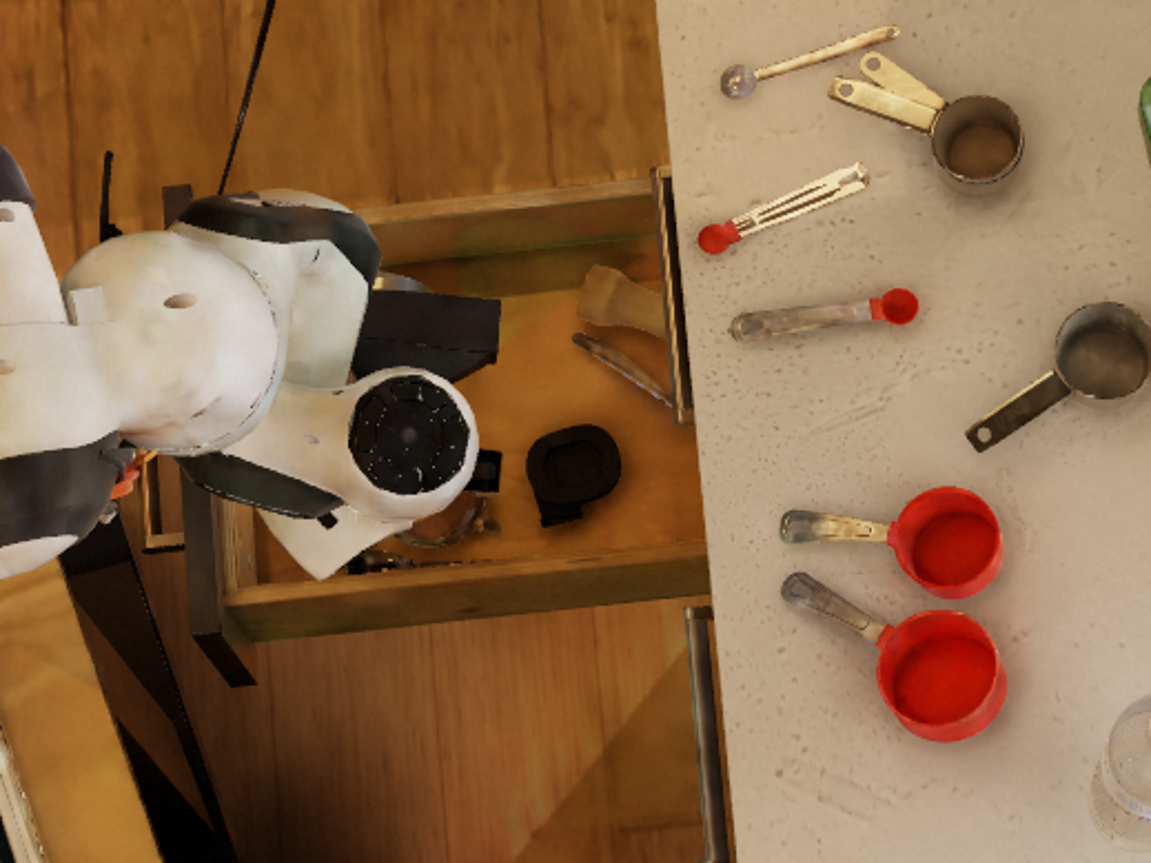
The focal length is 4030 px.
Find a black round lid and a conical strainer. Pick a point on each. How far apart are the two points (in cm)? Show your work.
Black round lid: at (582, 462), depth ≈ 273.3 cm
Conical strainer: at (626, 367), depth ≈ 274.7 cm
Offset in the image plane ≈ 7.1 cm
Depth offset = 274.7 - 273.3 = 1.4 cm
Distance = √(offset in the image plane² + depth offset²) = √(7.1² + 1.4²) = 7.2 cm
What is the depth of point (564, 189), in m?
2.71
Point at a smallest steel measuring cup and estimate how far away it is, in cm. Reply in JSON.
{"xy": [963, 140], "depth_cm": 247.3}
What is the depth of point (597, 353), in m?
2.75
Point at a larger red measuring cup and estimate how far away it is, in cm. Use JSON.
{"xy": [930, 662], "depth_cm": 238.5}
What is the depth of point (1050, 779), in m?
2.37
